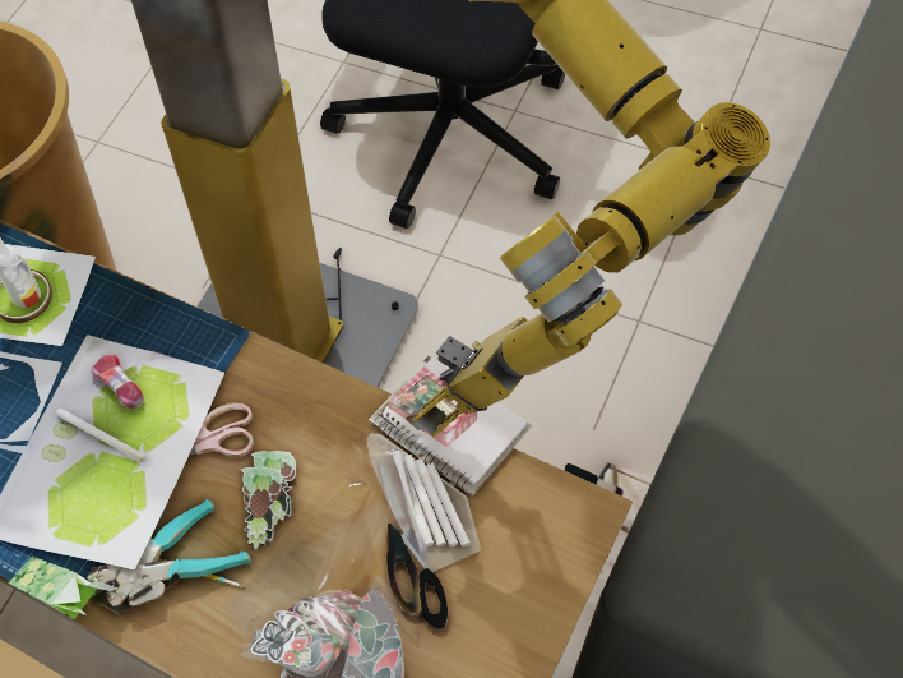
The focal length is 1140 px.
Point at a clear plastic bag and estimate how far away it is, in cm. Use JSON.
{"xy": [406, 479], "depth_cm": 142.9}
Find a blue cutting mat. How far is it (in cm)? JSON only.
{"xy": [149, 323], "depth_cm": 160.0}
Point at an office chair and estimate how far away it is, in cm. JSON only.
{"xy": [481, 47], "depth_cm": 214.5}
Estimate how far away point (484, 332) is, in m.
2.396
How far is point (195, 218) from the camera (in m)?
1.952
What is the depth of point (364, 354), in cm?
237.1
